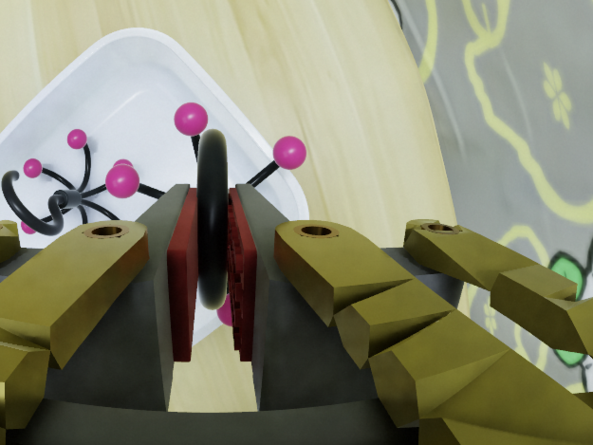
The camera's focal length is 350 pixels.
Prompt: Next, the distance between the black hook at column 46, row 229 and the spot at pixel column 59, row 5.
Response: 28.8 cm

Prompt: What's the distance to the black hook at column 46, row 229 from the camera position?
Response: 18.9 cm

Prompt: Is the spot at pixel column 294, row 97 farther from the camera than the spot at pixel column 534, row 368?
Response: yes

Prompt: Length of the straight line joining the spot at pixel column 425, row 188 and the spot at pixel column 37, row 122?
Response: 39.6 cm

Prompt: So how far away from us is the spot at pixel column 37, row 122 in this picture?
Response: 24.3 cm

Prompt: how far away is the spot at pixel column 33, row 298 from the camera in this shot
Response: 2.2 cm

